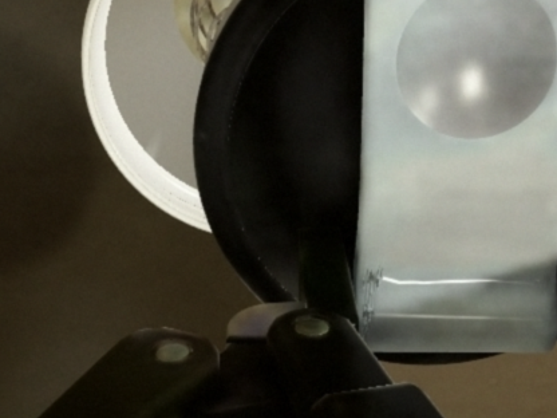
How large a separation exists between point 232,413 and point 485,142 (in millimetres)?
60

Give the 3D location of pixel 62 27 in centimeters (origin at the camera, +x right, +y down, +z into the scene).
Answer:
(-8.4, -7.1, 35.6)

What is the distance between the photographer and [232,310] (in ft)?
1.312

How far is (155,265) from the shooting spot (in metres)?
0.393

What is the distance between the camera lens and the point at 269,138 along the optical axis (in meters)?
0.166

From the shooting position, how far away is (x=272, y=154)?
16.7 cm

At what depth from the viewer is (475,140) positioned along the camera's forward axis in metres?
0.145

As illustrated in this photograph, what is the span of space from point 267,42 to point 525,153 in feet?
0.165

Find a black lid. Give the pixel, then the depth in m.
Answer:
(446,102), 0.145 m

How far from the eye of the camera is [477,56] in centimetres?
14.4

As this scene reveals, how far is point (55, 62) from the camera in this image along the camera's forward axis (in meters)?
0.361

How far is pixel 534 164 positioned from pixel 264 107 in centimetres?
4.9

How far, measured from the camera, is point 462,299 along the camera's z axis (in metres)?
0.157

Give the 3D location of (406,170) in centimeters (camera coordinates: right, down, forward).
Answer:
(2.0, -0.6, 14.7)
